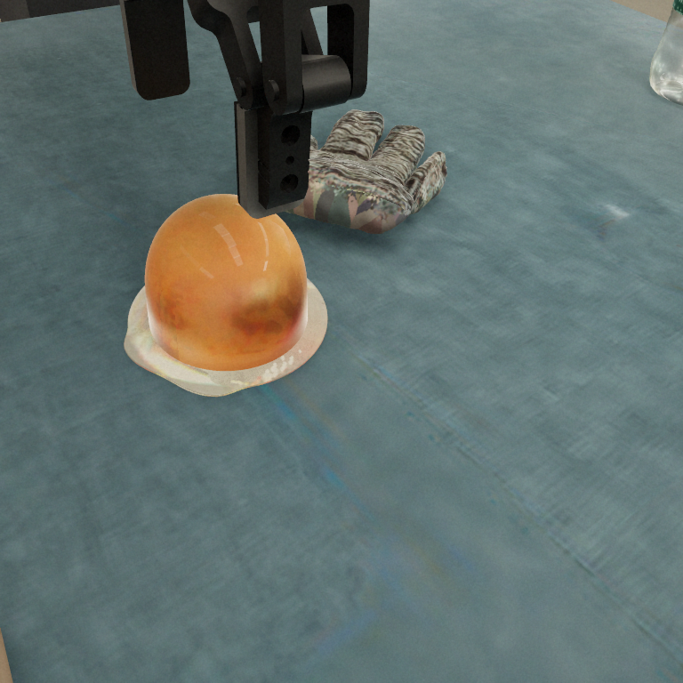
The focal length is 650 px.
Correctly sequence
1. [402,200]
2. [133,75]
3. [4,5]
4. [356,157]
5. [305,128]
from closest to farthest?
[305,128]
[133,75]
[402,200]
[356,157]
[4,5]

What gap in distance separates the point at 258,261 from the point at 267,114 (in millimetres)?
83

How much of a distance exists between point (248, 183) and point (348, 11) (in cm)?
6.1

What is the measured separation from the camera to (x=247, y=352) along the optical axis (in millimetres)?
274

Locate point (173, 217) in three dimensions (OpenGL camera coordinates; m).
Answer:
(-0.068, 0.051, -0.267)

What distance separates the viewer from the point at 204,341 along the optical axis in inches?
10.51

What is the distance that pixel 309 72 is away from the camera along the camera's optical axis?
162 mm

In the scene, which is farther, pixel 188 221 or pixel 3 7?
pixel 3 7

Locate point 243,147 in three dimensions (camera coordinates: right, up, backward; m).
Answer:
(-0.029, 0.057, -0.193)

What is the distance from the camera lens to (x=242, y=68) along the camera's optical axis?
0.17 m

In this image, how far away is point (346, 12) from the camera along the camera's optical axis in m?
0.16

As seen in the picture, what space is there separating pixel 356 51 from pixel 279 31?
0.070 feet

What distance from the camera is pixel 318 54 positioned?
0.595 ft

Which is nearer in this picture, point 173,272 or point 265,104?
point 265,104

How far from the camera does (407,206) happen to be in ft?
1.08

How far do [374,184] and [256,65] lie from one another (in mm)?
162

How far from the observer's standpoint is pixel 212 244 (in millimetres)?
253

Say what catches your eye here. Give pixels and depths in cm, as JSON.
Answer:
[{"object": "striped glove", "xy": [350, 172], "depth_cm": 33.7}, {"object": "jelly cup", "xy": [231, 293], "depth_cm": 25.6}]
